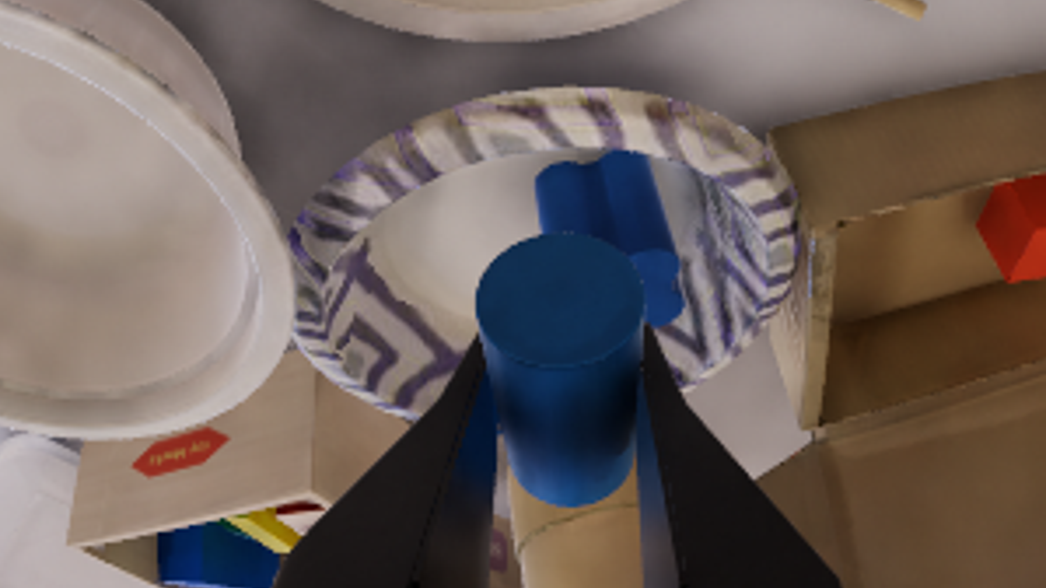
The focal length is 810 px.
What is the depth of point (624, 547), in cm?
31.1
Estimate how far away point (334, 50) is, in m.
0.198
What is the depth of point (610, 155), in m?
0.234
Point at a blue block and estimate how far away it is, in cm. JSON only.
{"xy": [550, 327], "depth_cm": 13.4}
